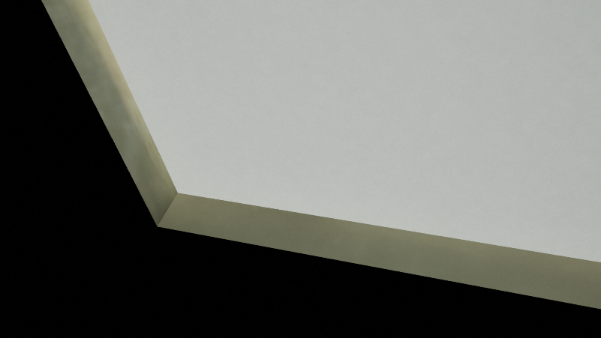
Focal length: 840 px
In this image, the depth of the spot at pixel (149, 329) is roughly one hundred sixty centimetres.
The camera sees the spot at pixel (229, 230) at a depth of one hundred twenty-six centimetres.
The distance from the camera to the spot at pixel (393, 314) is one hundred twenty-three centimetres.
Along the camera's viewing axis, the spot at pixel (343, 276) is one hundred twenty centimetres out.
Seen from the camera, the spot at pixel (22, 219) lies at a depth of one hundred forty-five centimetres.
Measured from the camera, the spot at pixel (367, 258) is one hundred seventeen centimetres away.
